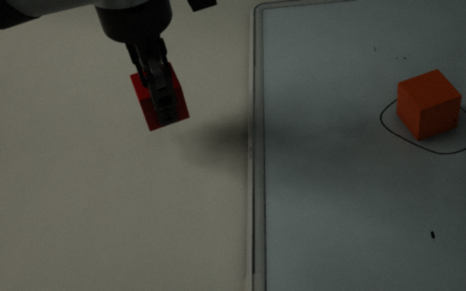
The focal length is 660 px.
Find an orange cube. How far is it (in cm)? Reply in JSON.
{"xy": [421, 105], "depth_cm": 70.3}
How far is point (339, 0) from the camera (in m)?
0.934
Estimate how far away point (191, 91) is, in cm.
86.9
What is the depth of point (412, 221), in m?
0.666
